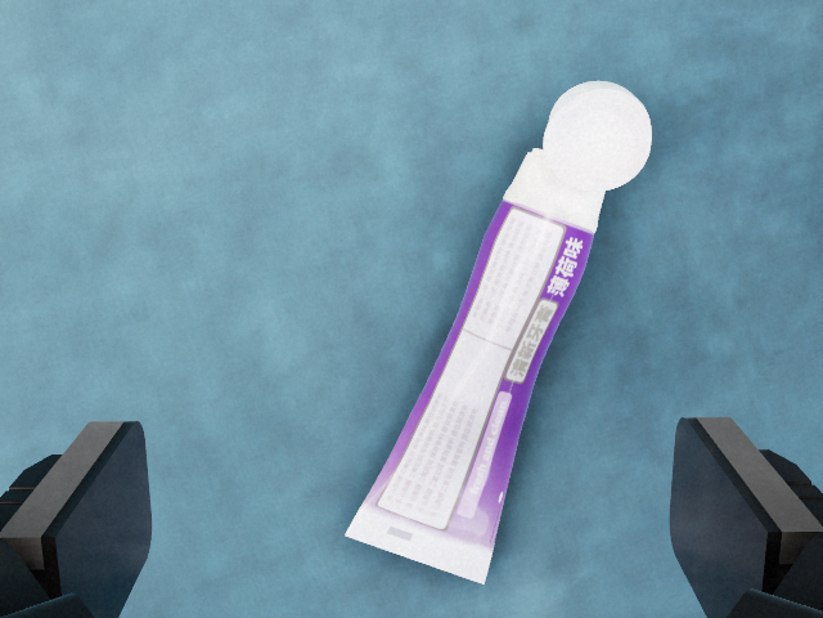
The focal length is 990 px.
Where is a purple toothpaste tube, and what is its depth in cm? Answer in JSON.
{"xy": [498, 340], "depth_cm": 32.2}
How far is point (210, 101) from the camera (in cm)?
34.2
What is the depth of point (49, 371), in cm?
34.8
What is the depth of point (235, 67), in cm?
34.1
